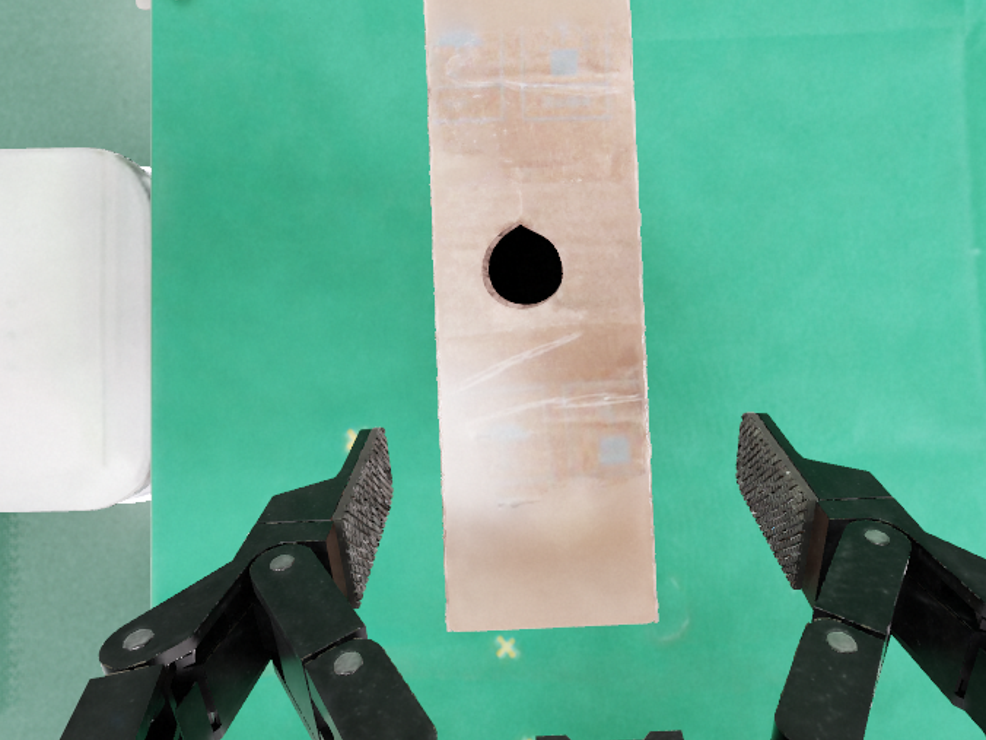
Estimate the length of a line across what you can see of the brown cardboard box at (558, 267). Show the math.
Physical size ≈ 5.1 cm
Edge pixels: (433, 272), (641, 264)
Size in the image = √((641 − 433)² + (272 − 264)²) = 208 px
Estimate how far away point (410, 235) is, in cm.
40.4
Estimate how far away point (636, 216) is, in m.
0.161
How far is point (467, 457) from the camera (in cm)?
15.9
